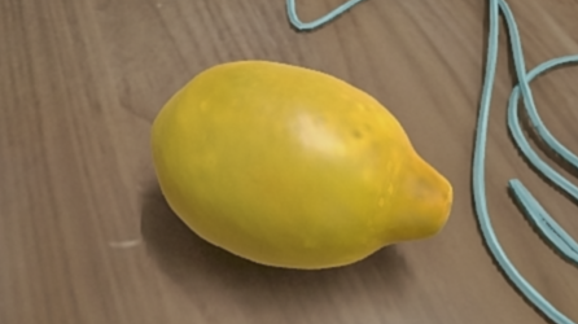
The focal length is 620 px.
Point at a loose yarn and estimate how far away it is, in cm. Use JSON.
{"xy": [572, 250], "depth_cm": 18.3}
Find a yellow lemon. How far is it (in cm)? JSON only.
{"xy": [342, 162], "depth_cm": 14.8}
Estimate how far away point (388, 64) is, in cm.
23.9
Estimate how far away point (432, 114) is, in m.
0.22
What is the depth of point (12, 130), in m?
0.24
